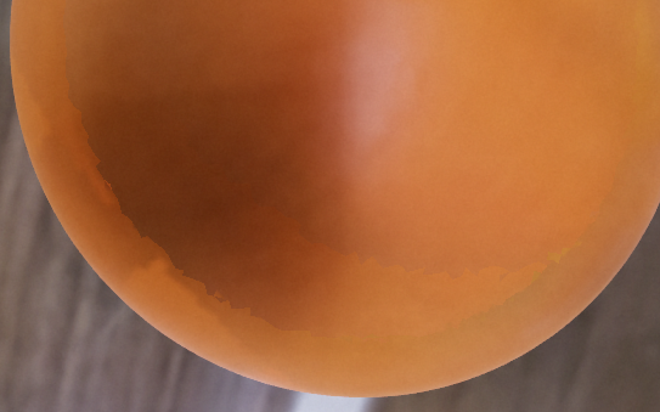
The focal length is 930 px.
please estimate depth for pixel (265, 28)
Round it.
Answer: About 3 inches.
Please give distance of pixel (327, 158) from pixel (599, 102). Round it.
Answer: About 1 inch.
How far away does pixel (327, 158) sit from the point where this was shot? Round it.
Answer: About 3 inches.
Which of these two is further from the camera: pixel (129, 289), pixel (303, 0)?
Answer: Pixel (129, 289).
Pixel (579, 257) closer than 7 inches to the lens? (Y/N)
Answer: Y.
